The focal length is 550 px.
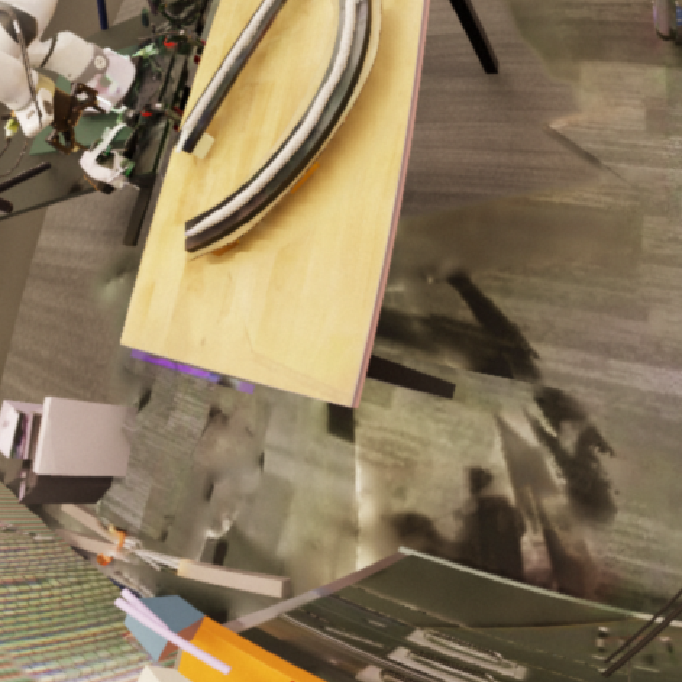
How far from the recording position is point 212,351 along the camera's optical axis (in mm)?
1040

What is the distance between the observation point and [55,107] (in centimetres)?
86.4

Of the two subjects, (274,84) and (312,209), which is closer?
(312,209)

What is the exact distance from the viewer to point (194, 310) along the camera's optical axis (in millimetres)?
1080

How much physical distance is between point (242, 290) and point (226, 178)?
261 mm

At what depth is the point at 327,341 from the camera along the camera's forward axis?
3.041ft

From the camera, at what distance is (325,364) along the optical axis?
0.92m

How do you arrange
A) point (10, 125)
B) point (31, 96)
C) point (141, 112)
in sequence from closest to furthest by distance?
point (31, 96) < point (10, 125) < point (141, 112)

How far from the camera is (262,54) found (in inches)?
44.11

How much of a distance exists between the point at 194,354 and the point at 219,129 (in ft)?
1.67

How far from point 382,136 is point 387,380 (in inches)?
18.59

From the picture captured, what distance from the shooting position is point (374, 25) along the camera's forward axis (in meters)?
0.92

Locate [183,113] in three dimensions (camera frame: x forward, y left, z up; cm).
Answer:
(124.7, 38.1, 57.0)

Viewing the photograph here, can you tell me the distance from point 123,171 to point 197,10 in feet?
1.67

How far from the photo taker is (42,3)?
96.7 centimetres

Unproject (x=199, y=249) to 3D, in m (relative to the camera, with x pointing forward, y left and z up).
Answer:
(1.036, 0.276, 0.179)

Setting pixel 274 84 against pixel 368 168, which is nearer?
pixel 368 168
